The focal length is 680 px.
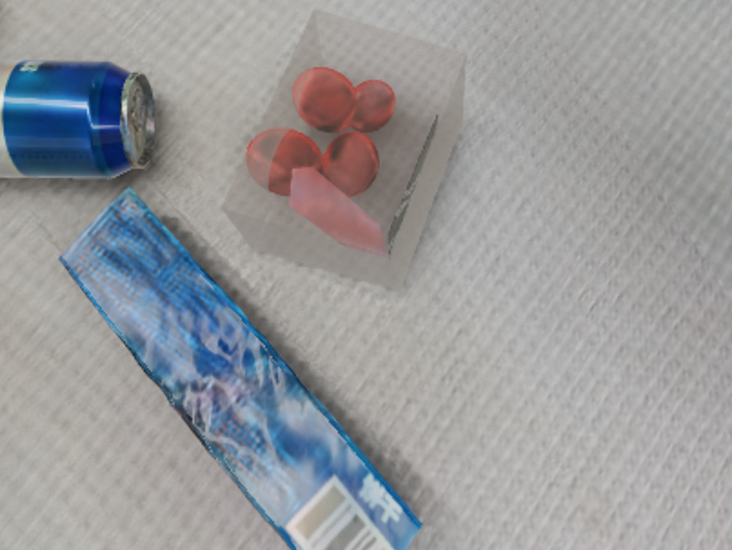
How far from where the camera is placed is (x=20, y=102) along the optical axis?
32.3cm

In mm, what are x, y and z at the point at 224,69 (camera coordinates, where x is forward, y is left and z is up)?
(400, 87, 126)

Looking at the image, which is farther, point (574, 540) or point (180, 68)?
point (180, 68)

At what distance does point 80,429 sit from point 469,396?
0.200m

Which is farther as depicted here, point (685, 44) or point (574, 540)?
point (685, 44)

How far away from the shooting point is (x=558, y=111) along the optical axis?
402 millimetres

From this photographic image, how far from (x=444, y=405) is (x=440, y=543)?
6.4cm

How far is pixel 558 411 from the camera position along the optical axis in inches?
14.35

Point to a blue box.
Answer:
(349, 509)

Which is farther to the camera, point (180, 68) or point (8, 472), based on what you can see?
point (180, 68)

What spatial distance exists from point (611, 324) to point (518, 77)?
6.10 inches

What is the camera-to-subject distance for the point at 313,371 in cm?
36.5

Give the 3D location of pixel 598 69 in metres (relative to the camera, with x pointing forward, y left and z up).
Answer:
(0.409, -0.144, 0.127)

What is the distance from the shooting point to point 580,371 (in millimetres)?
369

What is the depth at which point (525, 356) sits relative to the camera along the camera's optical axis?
370 millimetres

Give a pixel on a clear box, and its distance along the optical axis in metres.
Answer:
(316, 164), 0.304 metres

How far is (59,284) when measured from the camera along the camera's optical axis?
37.0cm

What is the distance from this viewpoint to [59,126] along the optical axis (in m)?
0.326

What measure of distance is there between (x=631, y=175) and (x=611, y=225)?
0.035 m
